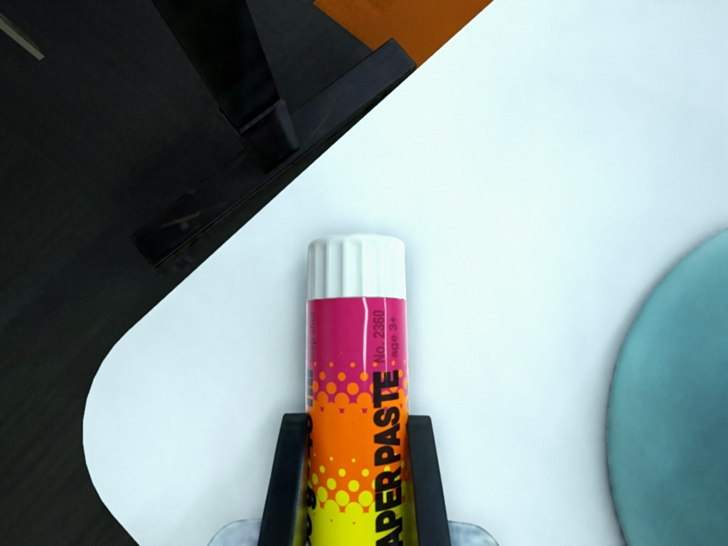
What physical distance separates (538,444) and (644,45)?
149 millimetres

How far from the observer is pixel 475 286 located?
132 millimetres

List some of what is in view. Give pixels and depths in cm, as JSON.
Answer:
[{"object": "multicoloured glue stick", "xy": [348, 425], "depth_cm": 9.6}]

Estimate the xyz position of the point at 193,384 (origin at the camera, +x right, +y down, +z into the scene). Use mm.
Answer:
(-56, 37, 128)

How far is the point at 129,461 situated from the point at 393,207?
0.395 feet

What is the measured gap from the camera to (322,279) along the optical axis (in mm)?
105

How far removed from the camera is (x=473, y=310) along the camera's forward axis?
0.13 metres

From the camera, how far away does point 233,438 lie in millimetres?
126

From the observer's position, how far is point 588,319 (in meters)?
0.13

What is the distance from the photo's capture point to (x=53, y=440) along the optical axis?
72.4cm

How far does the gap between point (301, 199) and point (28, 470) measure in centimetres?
92.0

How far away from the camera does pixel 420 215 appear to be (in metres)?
0.14

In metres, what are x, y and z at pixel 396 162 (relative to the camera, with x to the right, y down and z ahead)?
(0.011, -0.039, 0.138)

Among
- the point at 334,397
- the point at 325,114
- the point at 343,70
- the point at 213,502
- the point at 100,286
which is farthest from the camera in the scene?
the point at 343,70

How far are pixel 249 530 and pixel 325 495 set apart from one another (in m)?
0.02

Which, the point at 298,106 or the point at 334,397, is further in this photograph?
the point at 298,106

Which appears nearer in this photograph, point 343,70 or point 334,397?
point 334,397

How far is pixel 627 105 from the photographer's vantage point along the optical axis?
0.14 meters
